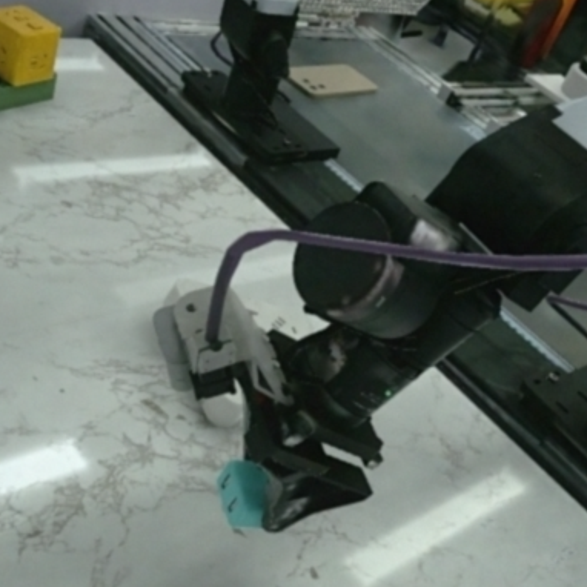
**Question:** What's the distance to point (111, 573) from the camera position? Round it.
**Answer:** 58 centimeters

**Question:** How far is the yellow cube socket at (31, 46) away from point (268, 351)? Round it.
**Answer:** 61 centimeters

**Question:** What distance is the phone at (346, 82) from the camera at? Round it.
**Answer:** 139 centimeters

**Question:** Any idea how far point (162, 388) is from the phone at (346, 82)? Round it.
**Answer:** 79 centimeters

**Question:** How far does point (435, 255) lie from the point of view of this shot? Round it.
**Answer:** 34 centimeters

**Question:** Could you figure out which of the yellow cube socket at (31, 46) and point (162, 388) is farther away?
**Answer:** The yellow cube socket at (31, 46)

**Question:** Depth estimate for point (509, 192), please. Round it.
**Answer:** 47 centimeters

**Question:** Need to know the nearer one: point (334, 14) or point (77, 76).
**Answer:** Point (77, 76)

